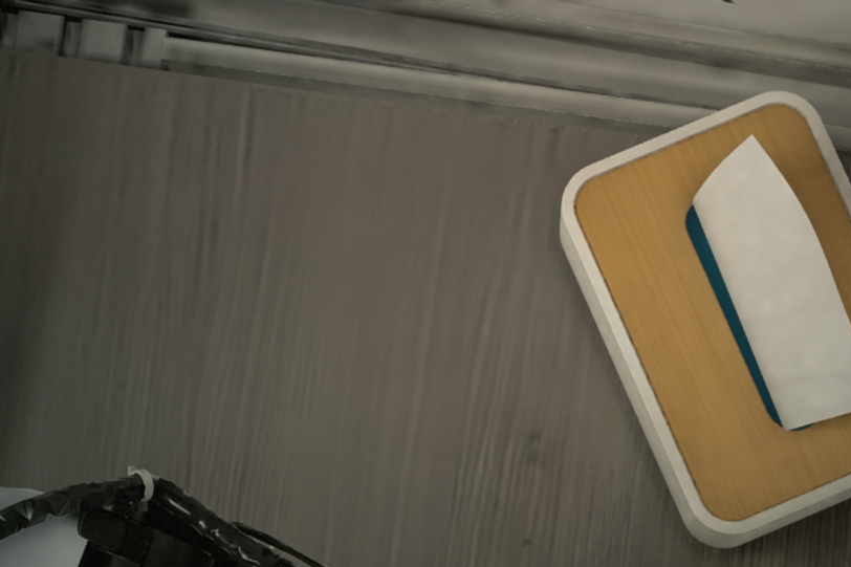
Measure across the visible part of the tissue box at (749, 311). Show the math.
True size ≈ 18.4 cm
Edge pixels: (670, 131), (835, 504)
Size in the image = √((835 − 670)² + (504 − 131)²) = 408 px
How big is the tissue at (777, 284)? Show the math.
True size ≈ 12.3 cm
Edge pixels: (720, 163), (839, 414)
Size in the image = √((839 − 720)² + (414 − 163)²) = 278 px
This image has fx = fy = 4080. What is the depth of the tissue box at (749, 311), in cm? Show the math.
Depth = focal length × true size / size in the image = 4080 × 18.4 / 408 = 184.0 cm
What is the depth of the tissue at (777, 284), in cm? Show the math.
Depth = focal length × true size / size in the image = 4080 × 12.3 / 278 = 180.5 cm
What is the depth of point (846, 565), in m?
1.867
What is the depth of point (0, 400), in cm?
187.2
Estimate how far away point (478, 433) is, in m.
1.875
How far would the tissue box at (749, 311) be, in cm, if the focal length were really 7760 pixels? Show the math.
Depth = focal length × true size / size in the image = 7760 × 18.4 / 408 = 350.0 cm
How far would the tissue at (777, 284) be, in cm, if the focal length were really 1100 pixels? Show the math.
Depth = focal length × true size / size in the image = 1100 × 12.3 / 278 = 48.7 cm
